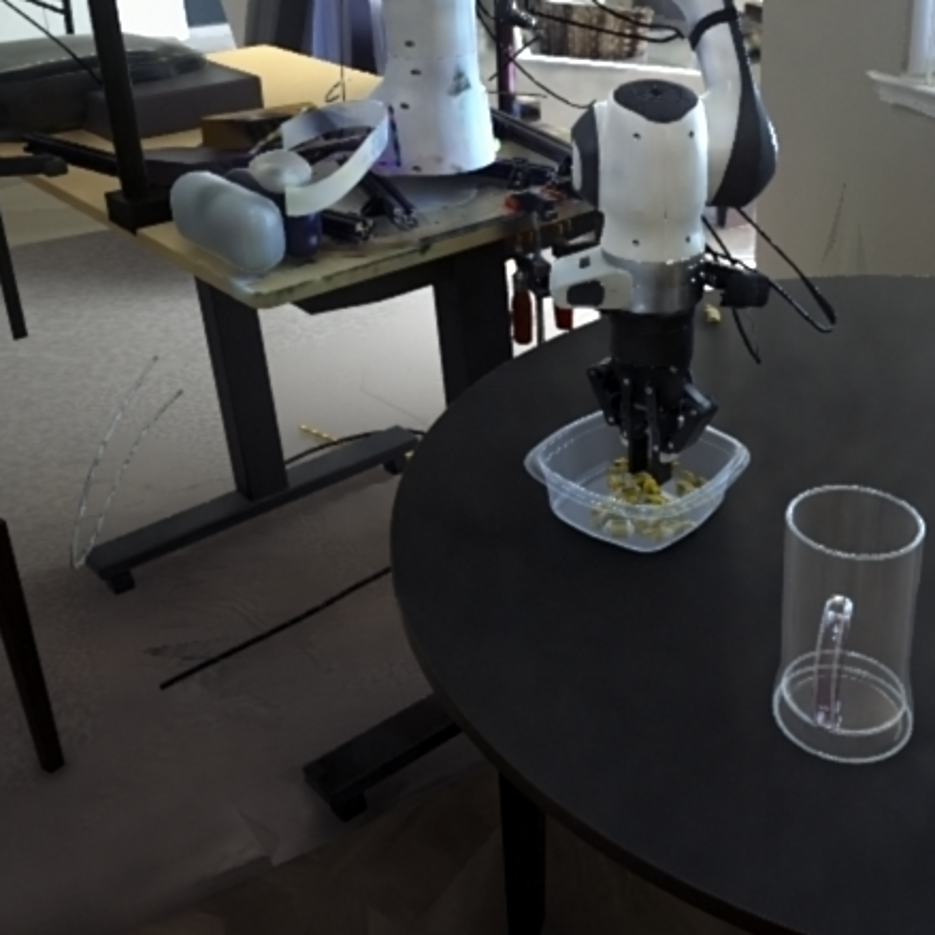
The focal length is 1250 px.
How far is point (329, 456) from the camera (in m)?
2.516
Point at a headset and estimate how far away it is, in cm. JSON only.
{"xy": [269, 201], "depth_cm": 137.0}
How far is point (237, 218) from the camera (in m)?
1.343
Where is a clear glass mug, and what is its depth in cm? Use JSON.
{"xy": [859, 642], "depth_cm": 80.6}
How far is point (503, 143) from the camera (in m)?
1.825
